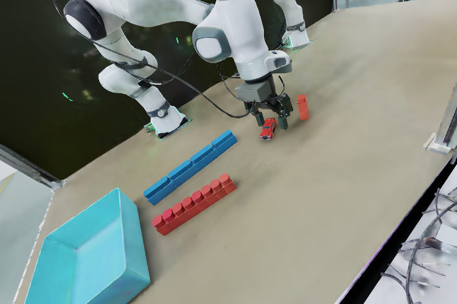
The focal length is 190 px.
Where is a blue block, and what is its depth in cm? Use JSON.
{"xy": [197, 159], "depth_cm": 71.3}
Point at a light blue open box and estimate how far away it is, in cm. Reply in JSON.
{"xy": [77, 286], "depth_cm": 54.5}
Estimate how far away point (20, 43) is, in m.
0.858
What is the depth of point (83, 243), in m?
0.654
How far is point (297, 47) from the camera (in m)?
1.335
